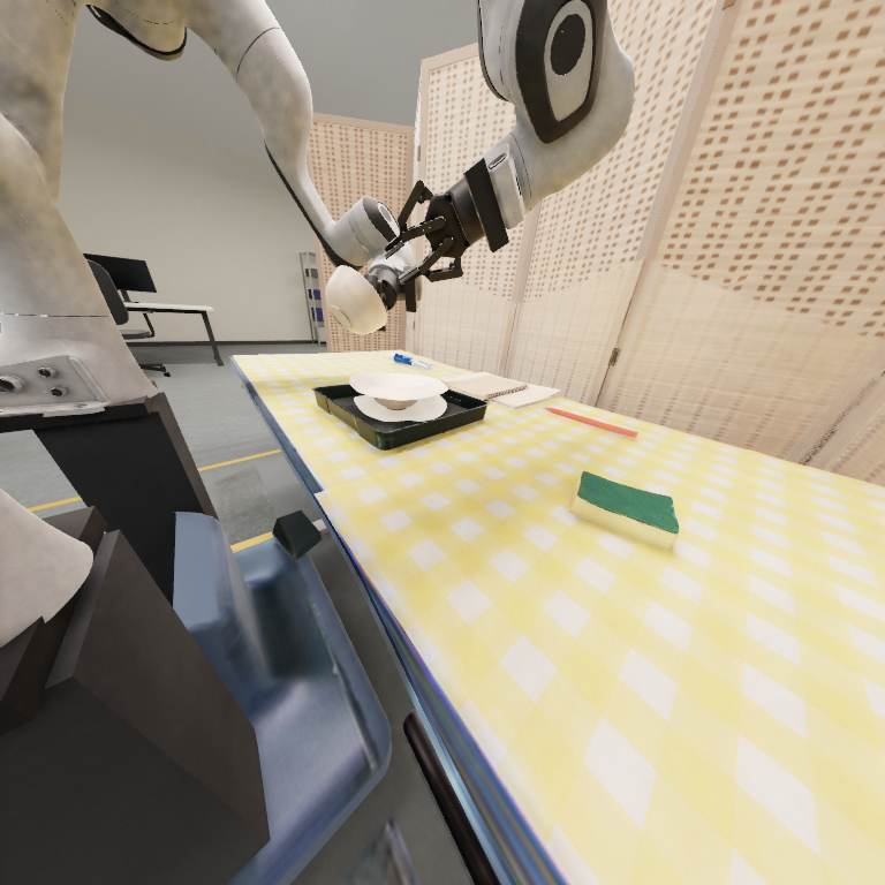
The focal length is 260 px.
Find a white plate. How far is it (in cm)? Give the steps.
Pixel: (413, 386)
Edge pixels: (352, 387), (446, 387)
Size in pixels = 446 − 352 = 94 px
Actual size ≈ 19.0 cm
Depth = focal length × actual size ÷ size in pixels = 260 × 19.0 ÷ 94 = 52.6 cm
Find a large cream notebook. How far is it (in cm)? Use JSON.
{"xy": [530, 398], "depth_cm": 70.9}
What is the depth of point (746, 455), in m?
0.487
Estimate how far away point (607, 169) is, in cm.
68.3
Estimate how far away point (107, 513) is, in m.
0.495
